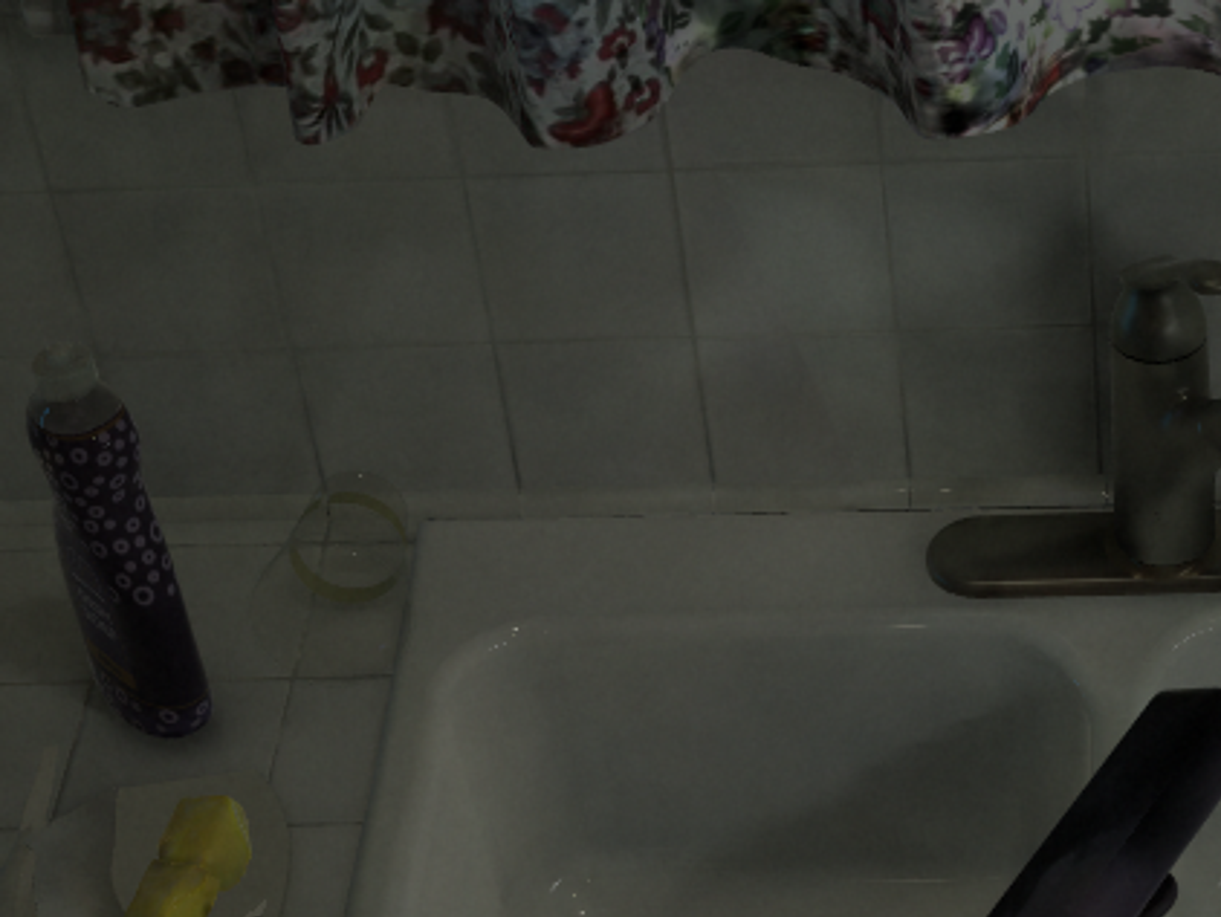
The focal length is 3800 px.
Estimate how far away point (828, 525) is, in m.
2.135
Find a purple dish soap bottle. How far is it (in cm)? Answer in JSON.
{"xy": [131, 663], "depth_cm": 200.9}
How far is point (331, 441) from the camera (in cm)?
214.3
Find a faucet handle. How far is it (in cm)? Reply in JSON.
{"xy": [1155, 296], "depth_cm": 195.6}
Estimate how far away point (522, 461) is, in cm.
214.8
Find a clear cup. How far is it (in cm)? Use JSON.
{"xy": [342, 577], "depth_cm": 212.7}
